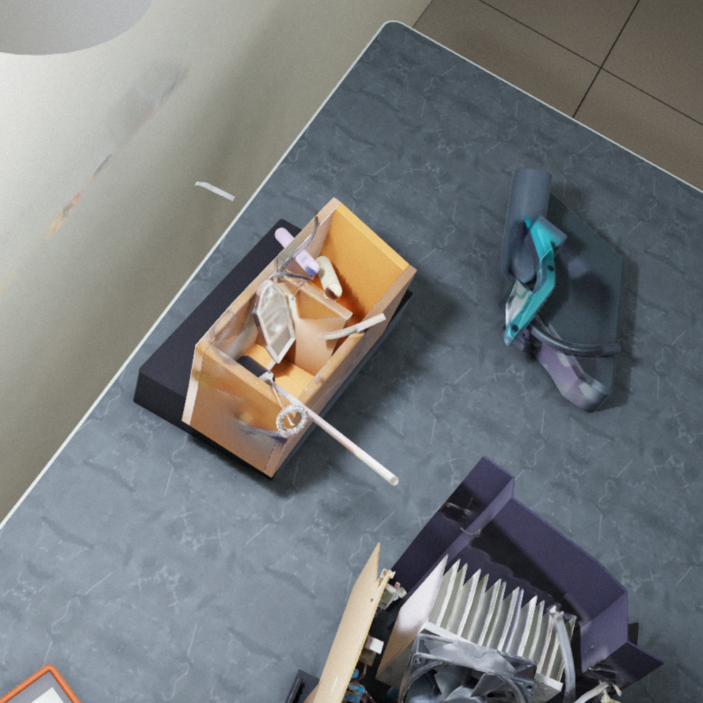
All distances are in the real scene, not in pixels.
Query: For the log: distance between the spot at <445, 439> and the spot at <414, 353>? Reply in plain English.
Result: Approximately 9.5 cm.
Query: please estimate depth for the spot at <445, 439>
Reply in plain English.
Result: Depth: 113.0 cm.
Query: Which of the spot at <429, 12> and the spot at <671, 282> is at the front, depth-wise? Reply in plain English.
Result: The nearer one is the spot at <671, 282>.
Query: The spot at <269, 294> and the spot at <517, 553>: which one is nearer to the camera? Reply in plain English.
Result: The spot at <517, 553>.
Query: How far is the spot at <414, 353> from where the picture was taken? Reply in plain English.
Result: Its depth is about 117.0 cm.
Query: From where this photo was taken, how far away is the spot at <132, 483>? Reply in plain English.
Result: Roughly 103.2 cm.
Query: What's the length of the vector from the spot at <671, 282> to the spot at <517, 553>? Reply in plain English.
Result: Somewhere around 58.5 cm.
